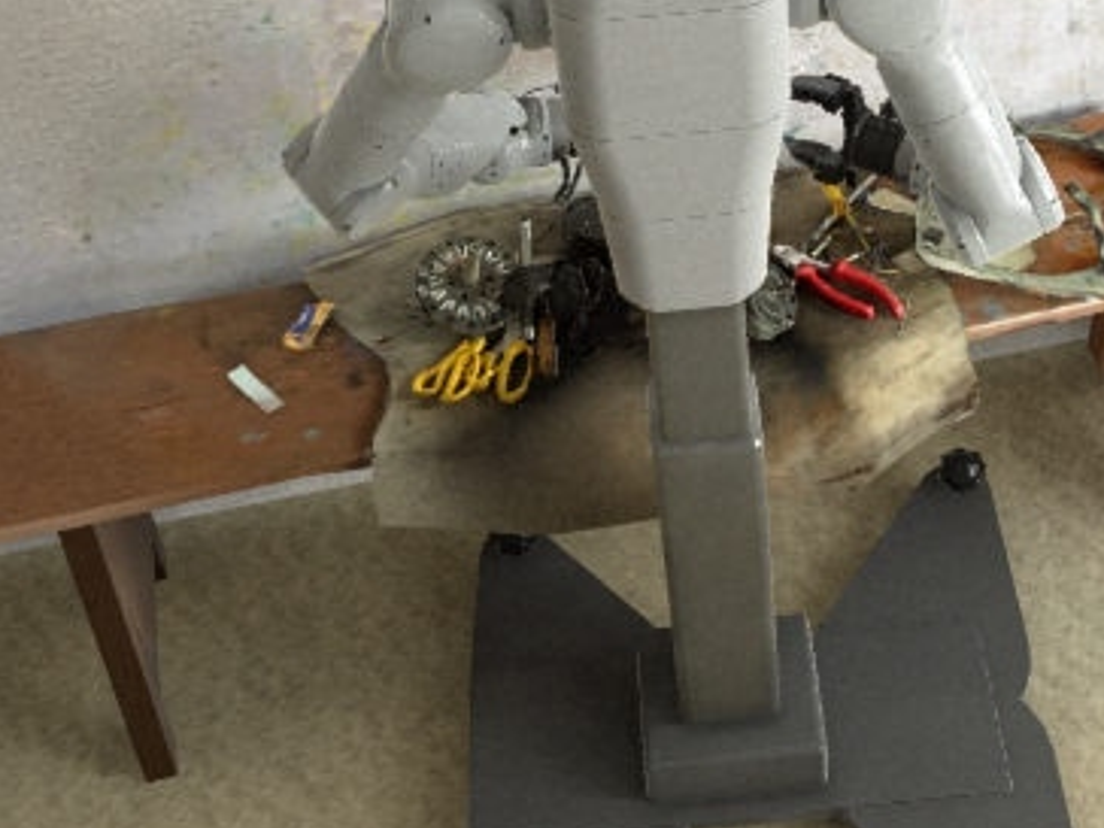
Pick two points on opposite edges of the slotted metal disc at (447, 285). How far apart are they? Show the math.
Real span ≈ 10.3 cm
Edges: (416, 285), (500, 285)
Apparent span = 500 - 416 = 84 px
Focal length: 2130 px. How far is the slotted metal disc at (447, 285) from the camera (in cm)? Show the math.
Depth = focal length · real span / apparent span = 2130 · 10.3 / 84 = 261.2 cm
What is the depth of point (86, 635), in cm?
291.2
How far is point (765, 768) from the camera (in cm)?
255.8
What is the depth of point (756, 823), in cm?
257.8
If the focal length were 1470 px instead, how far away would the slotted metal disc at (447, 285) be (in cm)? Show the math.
Depth = focal length · real span / apparent span = 1470 · 10.3 / 84 = 180.3 cm
